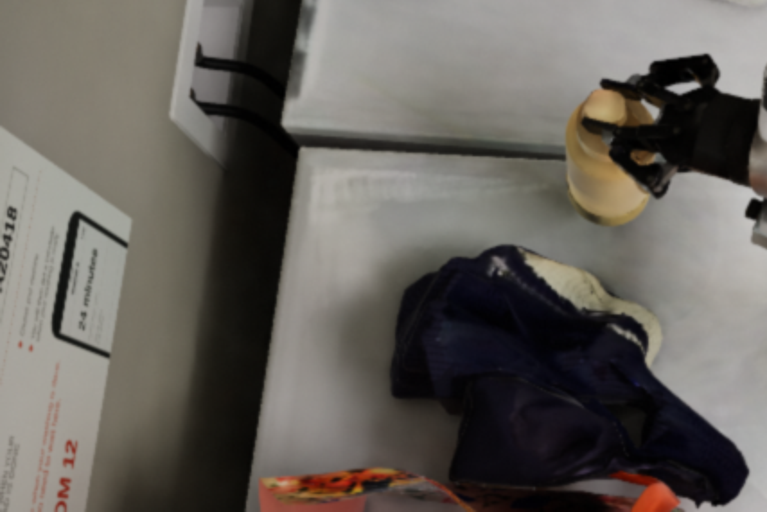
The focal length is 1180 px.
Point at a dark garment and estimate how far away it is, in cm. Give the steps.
Location: (575, 448)
Endpoints: (541, 488), (547, 384)
Size in the image = √((547 − 541)² + (488 − 384)²) = 104 px
Physical size ≈ 10.2 cm
Distance = focal length × physical size / size in the image = 1180 × 10.2 / 104 = 115.7 cm
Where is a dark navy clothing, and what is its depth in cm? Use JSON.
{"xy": [561, 311], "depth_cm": 125.3}
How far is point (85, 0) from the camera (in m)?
1.197
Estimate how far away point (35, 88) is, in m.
1.100
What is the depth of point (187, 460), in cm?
153.5
